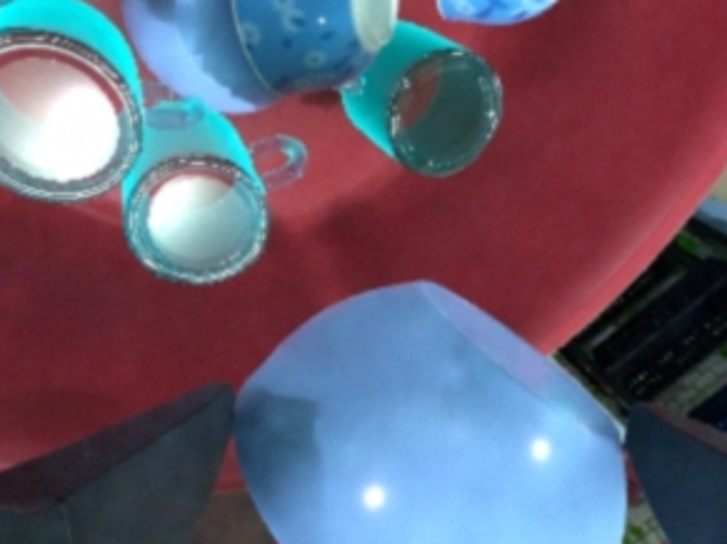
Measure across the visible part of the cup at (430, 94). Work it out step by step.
Actual size ≈ 6.1 cm
Edges: (380, 147), (471, 52)
Size in pixels = sqrt((471 - 380)^2 + (147 - 52)^2) = 132 px
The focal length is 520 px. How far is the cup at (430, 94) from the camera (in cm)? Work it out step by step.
Distance = focal length * actual size / size in pixels = 520 * 6.1 / 132 = 24.0 cm
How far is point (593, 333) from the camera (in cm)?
154.7
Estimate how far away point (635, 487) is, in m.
1.27
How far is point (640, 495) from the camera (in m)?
1.27
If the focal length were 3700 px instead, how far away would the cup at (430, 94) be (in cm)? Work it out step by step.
Distance = focal length * actual size / size in pixels = 3700 * 6.1 / 132 = 171.0 cm
